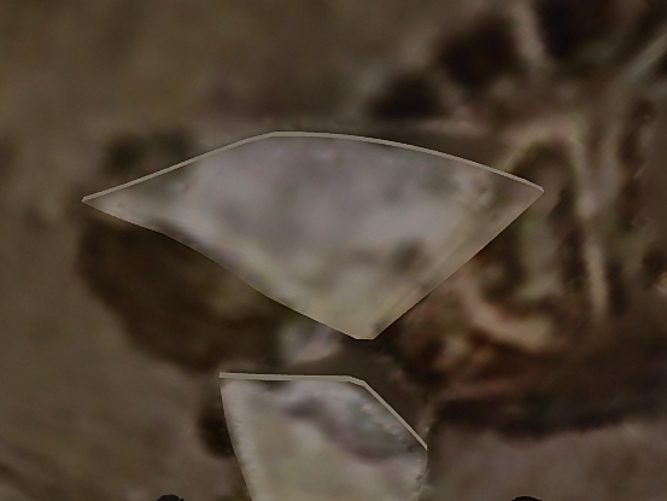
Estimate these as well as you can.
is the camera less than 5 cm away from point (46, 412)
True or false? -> False.
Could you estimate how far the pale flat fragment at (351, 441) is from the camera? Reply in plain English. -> About 10.1 cm from the camera.
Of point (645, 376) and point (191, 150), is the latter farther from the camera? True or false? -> False.
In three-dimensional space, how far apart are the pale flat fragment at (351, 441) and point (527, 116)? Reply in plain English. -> I'd say 6.0 cm.
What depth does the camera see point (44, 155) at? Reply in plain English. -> About 7.7 cm from the camera.
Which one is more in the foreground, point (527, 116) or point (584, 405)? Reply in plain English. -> That would be point (527, 116).
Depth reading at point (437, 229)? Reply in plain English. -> About 8.1 cm.
